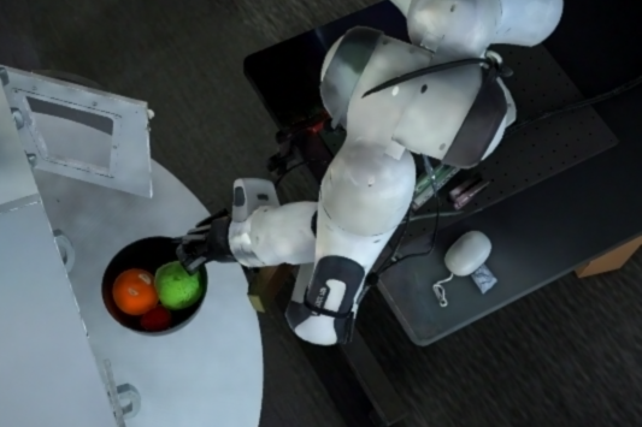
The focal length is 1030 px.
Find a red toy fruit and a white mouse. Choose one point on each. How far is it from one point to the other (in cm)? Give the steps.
Red toy fruit: at (158, 315), depth ≈ 161.6 cm
White mouse: at (455, 259), depth ≈ 163.6 cm
Gap across the image ≈ 47.7 cm
Depth gap = 163.6 - 161.6 = 2.0 cm
Distance = sqrt(gap across the image^2 + depth gap^2) = sqrt(47.7^2 + 2.0^2) = 47.7 cm
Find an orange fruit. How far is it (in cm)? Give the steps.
Pixel: (141, 292)
Edge pixels: (136, 269), (136, 315)
Size in pixels = 315 - 269 = 46 px
True size ≈ 7.2 cm
Distance = focal length * true size / size in pixels = 1030 * 7.2 / 46 = 161.2 cm
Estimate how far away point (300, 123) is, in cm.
173.0
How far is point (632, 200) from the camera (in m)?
1.73
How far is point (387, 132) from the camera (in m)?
1.17
